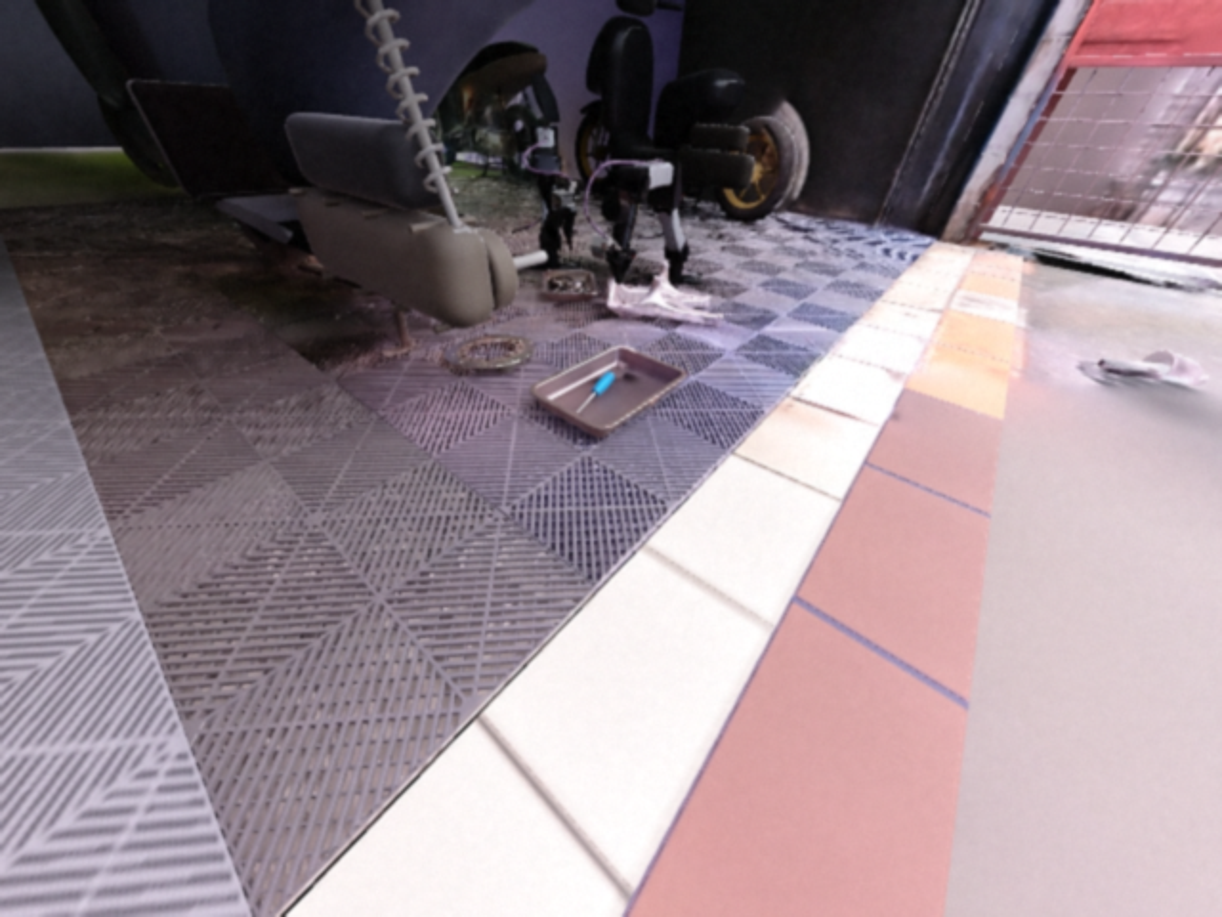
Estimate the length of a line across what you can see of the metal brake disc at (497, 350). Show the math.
Real span: about 22.8 cm
Edge pixels: (445, 357), (536, 346)
Apparent span = sqrt((536 - 445)^2 + (357 - 346)^2) = 92 px
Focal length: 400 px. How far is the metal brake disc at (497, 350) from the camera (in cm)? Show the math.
Distance = focal length * real span / apparent span = 400 * 22.8 / 92 = 99.1 cm
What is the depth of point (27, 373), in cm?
89.1
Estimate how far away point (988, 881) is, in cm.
37.0
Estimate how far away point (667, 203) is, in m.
1.242
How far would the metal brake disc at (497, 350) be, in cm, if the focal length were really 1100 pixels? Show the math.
Distance = focal length * real span / apparent span = 1100 * 22.8 / 92 = 272.6 cm
